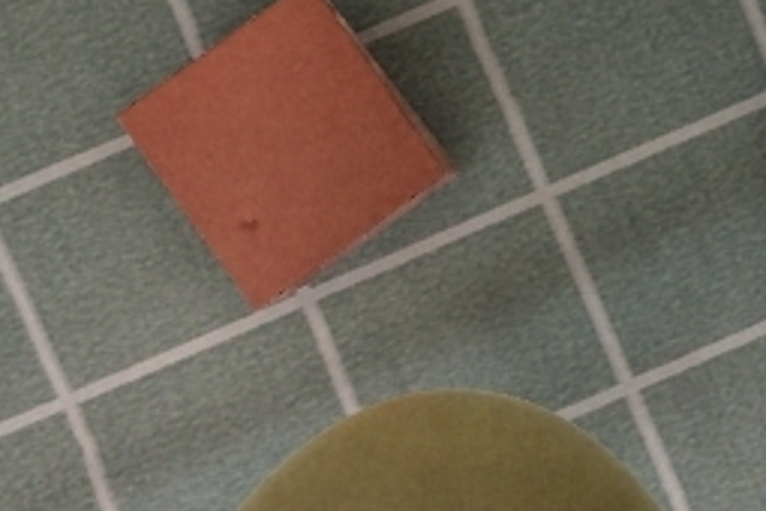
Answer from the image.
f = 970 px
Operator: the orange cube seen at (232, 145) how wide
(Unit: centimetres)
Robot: 3.5 cm
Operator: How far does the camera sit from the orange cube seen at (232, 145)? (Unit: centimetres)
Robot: 14.1 cm
